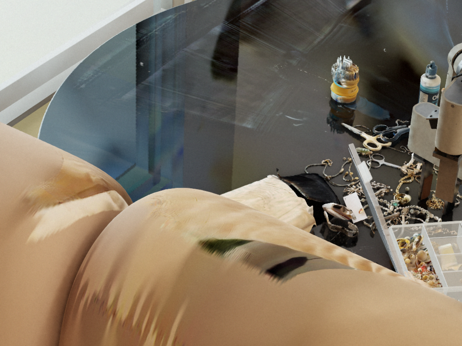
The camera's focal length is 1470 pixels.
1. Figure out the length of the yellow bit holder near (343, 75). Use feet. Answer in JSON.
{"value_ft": 0.3}
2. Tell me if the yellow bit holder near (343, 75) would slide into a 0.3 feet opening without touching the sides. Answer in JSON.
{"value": true}
